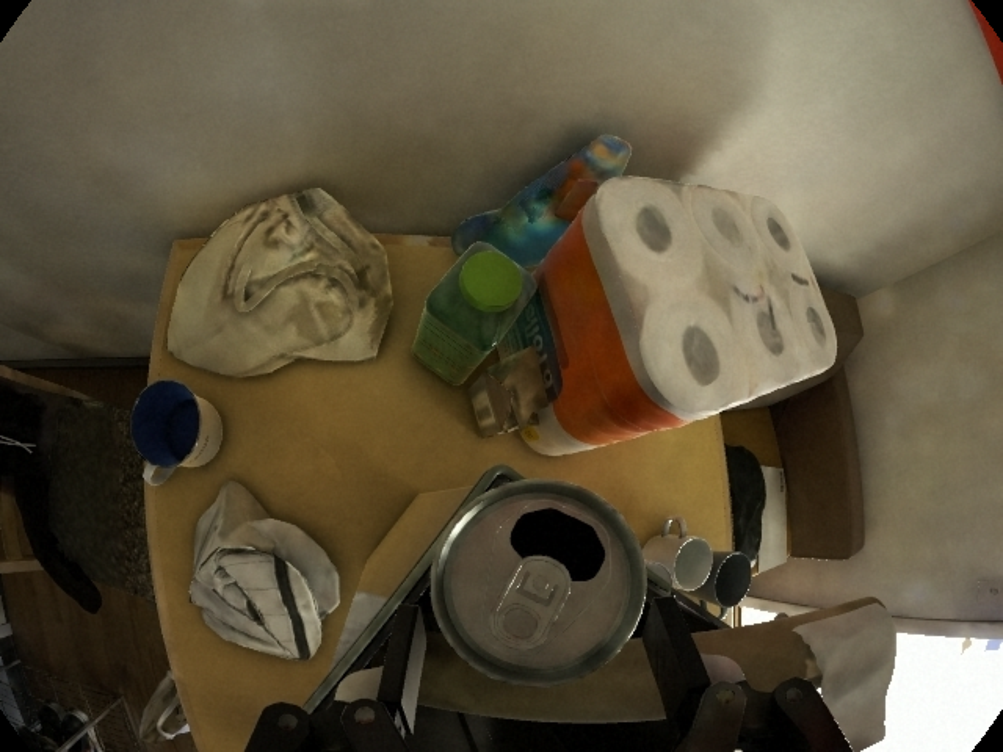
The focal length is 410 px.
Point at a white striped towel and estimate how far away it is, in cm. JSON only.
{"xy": [293, 583], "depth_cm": 36.6}
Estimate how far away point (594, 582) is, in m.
0.094
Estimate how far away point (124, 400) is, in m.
0.979
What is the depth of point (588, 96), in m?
0.359
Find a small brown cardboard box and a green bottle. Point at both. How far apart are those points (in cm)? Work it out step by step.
Small brown cardboard box: at (499, 395), depth ≈ 42.5 cm
Green bottle: at (442, 331), depth ≈ 40.4 cm
Gap across the image ≈ 8.5 cm
Depth gap = 42.5 − 40.4 = 2.1 cm
Straight-line distance = √(gap across the image² + depth gap²) = √(8.5² + 2.1²) = 8.8 cm
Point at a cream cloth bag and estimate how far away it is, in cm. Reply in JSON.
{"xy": [270, 276], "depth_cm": 40.6}
